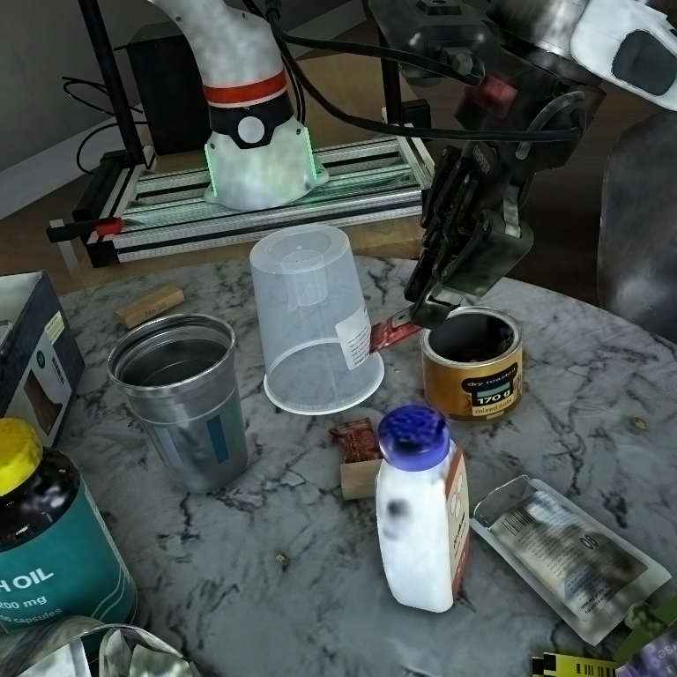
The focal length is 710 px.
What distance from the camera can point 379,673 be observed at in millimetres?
426

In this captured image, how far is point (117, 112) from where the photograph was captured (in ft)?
3.900

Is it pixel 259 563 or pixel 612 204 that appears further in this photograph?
pixel 612 204

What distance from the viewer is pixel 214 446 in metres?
0.540

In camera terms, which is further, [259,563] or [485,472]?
[485,472]

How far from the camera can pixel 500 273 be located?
41.0cm

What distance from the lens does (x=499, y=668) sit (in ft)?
1.368

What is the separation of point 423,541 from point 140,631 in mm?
164

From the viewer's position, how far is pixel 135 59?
1.279m

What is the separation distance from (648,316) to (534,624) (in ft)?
2.834

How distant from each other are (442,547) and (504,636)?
7.8 centimetres

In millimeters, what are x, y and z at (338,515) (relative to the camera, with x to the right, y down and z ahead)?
(0, 132, 532)

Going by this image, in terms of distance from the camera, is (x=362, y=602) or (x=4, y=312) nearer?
(x=362, y=602)

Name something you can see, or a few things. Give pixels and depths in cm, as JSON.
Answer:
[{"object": "translucent plastic container", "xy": [302, 311], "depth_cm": 58.2}, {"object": "red packet", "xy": [398, 331], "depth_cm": 47.8}, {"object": "grey tapered container", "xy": [177, 401], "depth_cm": 50.0}, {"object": "blue capped bottle", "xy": [404, 515], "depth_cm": 39.6}]

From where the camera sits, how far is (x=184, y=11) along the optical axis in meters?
0.859

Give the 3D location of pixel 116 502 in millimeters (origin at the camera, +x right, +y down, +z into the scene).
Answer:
(-180, 133, 577)

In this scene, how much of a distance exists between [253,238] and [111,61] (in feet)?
1.376

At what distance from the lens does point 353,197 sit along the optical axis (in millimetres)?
992
